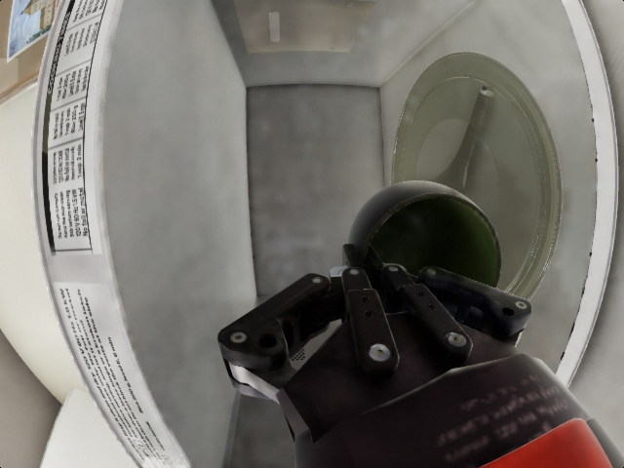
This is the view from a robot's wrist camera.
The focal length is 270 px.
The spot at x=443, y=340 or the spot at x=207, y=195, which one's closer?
the spot at x=443, y=340
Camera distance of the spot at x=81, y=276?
~6.8 centimeters
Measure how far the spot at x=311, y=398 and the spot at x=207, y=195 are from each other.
~16.2 centimeters
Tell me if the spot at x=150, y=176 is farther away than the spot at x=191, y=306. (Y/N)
N
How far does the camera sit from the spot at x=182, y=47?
~11.6 centimeters
